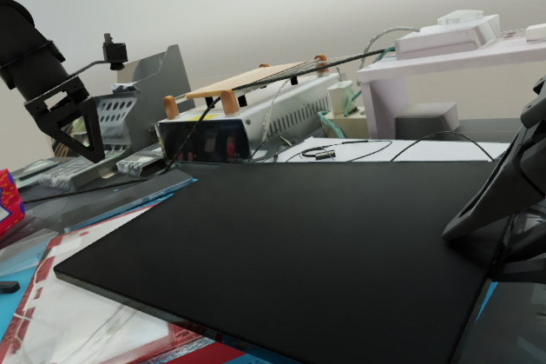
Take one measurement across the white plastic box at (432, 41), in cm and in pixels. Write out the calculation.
Real span ~ 13.3 cm
Endpoints: (395, 48), (499, 29)
Span in pixels = sqrt((499 - 395)**2 + (48 - 29)**2) = 106 px
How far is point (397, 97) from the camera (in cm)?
58.8
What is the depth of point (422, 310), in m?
0.212
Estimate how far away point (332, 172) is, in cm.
41.7
